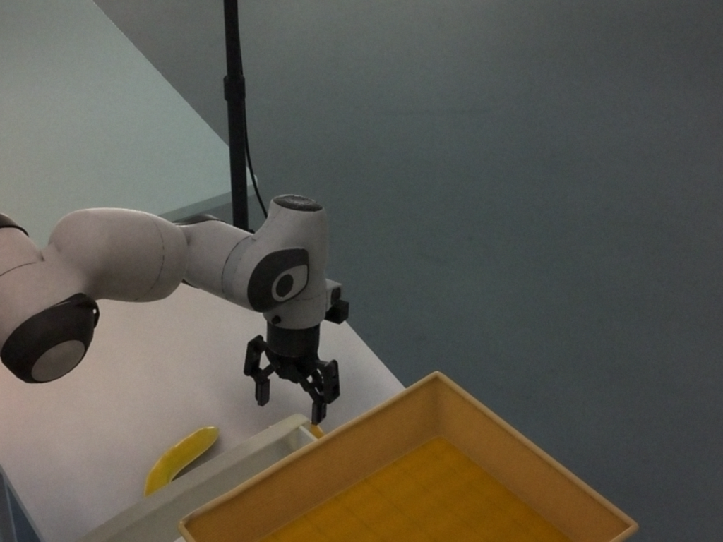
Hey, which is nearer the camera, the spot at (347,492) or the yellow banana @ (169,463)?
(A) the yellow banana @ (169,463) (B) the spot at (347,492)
B
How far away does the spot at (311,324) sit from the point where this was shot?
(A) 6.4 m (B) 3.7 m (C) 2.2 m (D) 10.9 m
C
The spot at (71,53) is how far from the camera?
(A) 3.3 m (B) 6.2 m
A
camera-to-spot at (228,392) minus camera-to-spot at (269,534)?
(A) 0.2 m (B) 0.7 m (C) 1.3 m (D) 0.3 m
B
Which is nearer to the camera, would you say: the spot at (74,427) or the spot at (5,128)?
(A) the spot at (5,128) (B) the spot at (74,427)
B
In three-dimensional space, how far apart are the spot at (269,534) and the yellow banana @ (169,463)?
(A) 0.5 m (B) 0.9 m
A
